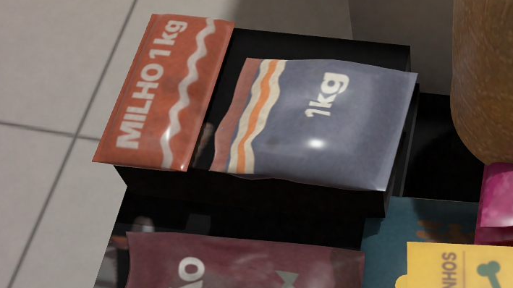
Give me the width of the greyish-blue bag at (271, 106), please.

8.3 inches

